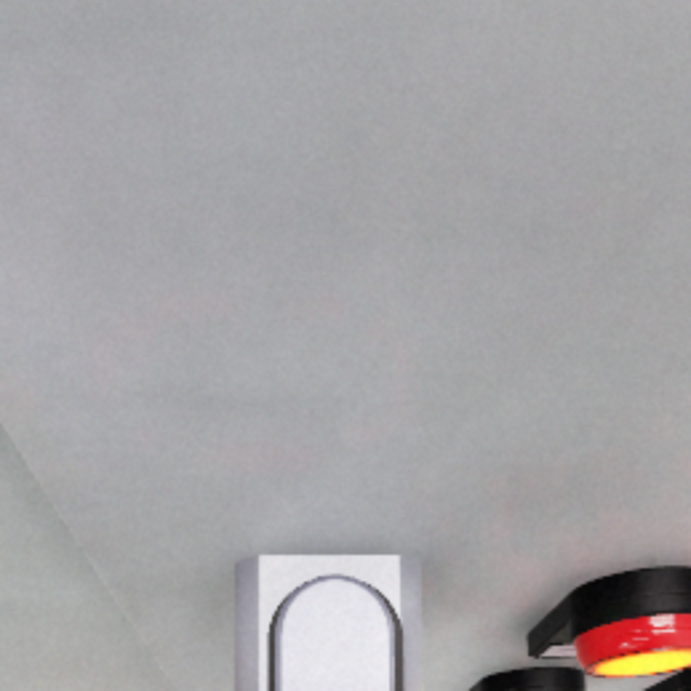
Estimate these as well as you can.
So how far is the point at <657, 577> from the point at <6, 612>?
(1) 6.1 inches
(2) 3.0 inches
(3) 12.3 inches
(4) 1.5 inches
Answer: 1
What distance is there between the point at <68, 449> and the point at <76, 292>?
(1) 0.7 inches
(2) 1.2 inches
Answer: 2
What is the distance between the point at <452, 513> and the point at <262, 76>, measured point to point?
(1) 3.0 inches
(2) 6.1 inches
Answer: 1
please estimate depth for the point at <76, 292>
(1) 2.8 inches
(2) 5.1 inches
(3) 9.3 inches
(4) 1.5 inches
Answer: 1
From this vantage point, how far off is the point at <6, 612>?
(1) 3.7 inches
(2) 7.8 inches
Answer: 2
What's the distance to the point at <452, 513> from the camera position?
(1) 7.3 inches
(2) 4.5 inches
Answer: 2
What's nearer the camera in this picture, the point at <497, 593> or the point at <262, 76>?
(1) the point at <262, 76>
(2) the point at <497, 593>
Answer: 1
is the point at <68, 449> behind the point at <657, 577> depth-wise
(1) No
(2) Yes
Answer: 1
